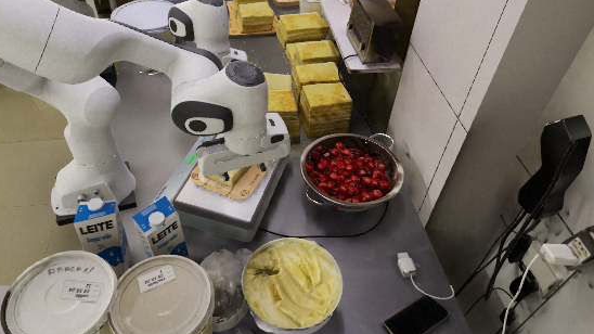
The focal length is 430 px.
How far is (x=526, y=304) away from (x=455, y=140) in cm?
42.7

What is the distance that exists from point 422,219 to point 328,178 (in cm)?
29.1

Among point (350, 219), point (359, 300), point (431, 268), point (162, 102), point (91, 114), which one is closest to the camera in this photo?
point (91, 114)

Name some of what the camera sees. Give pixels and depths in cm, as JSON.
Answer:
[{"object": "smartphone", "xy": [410, 331], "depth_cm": 94.9}]

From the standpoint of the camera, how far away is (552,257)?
802 mm

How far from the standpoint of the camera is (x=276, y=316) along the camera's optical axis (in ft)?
2.792

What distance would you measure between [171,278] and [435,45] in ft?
2.707

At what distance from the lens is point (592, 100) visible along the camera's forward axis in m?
0.814

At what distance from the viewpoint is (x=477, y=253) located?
1.225 metres

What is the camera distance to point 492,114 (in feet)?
3.031

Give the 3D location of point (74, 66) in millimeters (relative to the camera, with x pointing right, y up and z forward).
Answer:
(-333, 150, 629)

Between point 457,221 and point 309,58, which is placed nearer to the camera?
point 457,221

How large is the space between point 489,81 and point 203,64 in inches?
22.11

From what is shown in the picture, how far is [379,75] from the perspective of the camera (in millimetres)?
1935

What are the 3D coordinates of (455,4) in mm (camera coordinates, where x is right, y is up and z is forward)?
(354, 362, 972)

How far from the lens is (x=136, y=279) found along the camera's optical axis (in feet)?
2.624

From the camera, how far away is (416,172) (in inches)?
48.39

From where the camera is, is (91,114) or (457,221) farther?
(457,221)
